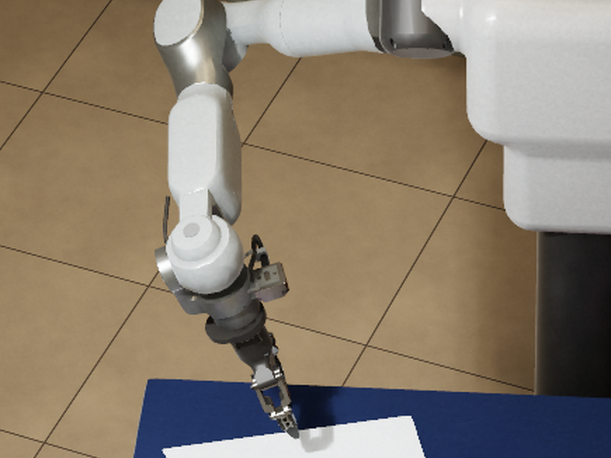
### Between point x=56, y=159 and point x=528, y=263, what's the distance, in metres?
0.88

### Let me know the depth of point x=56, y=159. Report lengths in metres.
6.05

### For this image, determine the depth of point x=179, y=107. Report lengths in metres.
4.32

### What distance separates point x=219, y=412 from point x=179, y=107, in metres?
0.44

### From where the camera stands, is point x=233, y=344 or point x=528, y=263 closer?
point x=233, y=344

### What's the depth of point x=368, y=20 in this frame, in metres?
4.22

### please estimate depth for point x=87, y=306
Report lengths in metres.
5.76

